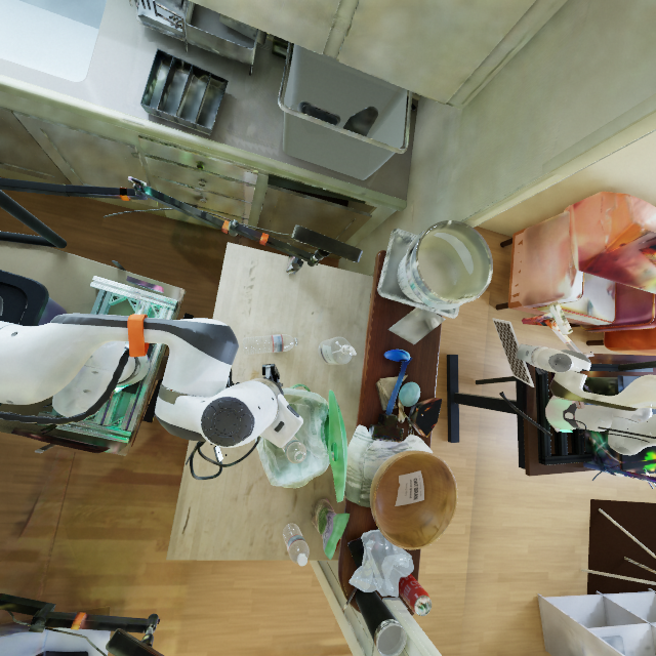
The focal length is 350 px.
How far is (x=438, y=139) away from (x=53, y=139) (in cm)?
150.9

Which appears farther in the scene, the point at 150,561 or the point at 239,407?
the point at 150,561

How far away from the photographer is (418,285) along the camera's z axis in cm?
108.3

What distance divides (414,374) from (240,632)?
73.05 inches

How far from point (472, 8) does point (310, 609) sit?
2.753 m

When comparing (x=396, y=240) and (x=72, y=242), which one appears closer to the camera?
(x=396, y=240)

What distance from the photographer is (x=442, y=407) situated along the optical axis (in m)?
2.454

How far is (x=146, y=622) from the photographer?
33.28 inches

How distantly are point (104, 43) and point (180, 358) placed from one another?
52.43 inches

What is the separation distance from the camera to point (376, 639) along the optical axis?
0.934 m

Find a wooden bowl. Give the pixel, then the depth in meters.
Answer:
[405,515], 1.140 meters

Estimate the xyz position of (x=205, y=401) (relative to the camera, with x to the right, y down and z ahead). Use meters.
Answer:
(-0.173, 0.103, 0.499)

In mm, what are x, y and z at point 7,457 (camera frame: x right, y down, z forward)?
(-1561, 632, 1723)

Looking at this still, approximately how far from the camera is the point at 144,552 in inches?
72.94

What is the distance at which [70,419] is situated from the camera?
1.647 ft

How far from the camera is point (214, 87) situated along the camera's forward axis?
4.248 ft

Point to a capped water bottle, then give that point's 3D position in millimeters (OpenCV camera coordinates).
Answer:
(291, 535), at (-116, 664, 1131)

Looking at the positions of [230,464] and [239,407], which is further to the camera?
[230,464]

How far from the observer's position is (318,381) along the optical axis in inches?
51.01

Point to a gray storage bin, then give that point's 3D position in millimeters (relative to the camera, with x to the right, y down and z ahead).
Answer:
[318,108], at (-34, -773, 1244)
